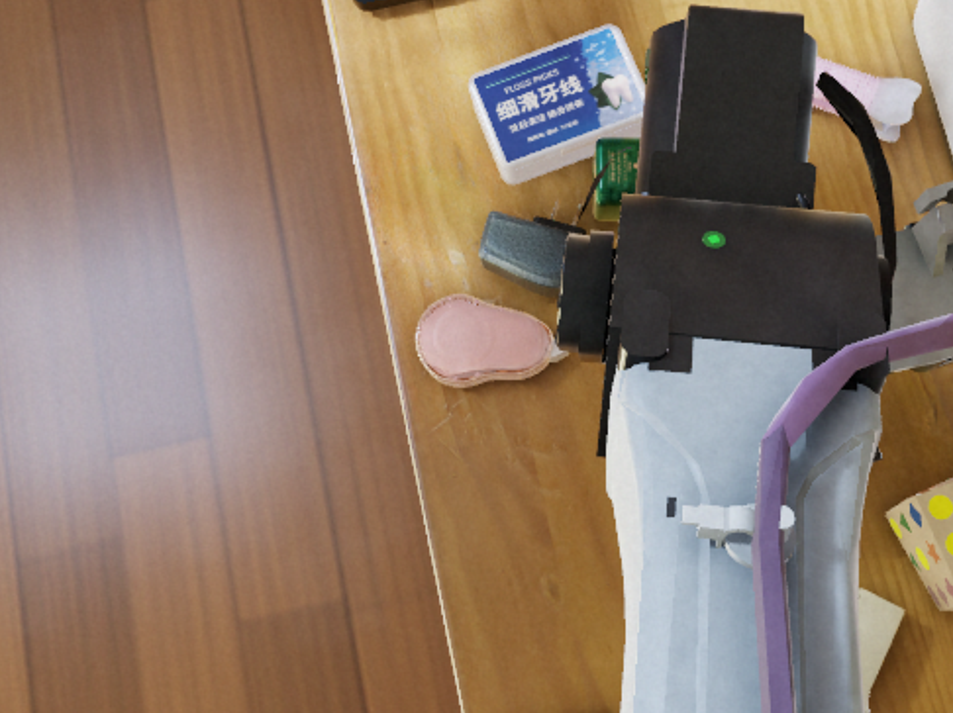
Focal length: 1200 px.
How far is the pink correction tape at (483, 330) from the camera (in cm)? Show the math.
Physical size ≈ 7.3 cm
Opposite edges: (416, 347), (548, 328)
Apparent size = √((548 − 416)² + (347 − 328)²) = 133 px
Depth = focal length × physical size / apparent size = 1200 × 7.3 / 133 = 65.9 cm
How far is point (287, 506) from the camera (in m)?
1.403
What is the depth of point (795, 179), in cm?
36.4
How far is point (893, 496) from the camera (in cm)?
63.4
